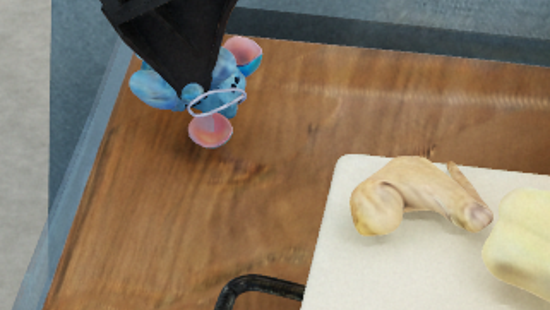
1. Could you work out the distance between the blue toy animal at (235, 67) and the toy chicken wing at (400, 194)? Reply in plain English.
Straight-line distance, the blue toy animal at (235, 67) to the toy chicken wing at (400, 194): 0.23m.
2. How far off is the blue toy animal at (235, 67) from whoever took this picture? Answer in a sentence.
The distance between the camera and the blue toy animal at (235, 67) comes out to 1.38m.
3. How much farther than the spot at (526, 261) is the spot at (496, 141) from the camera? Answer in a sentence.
Along the viewing axis, the spot at (496, 141) lies beyond the spot at (526, 261) by 0.29m.
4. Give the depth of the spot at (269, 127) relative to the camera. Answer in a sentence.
Measured from the camera, the spot at (269, 127) is 1.43m away.
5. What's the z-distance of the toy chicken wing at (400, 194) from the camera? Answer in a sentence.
Seen from the camera, the toy chicken wing at (400, 194) lies at a depth of 1.18m.
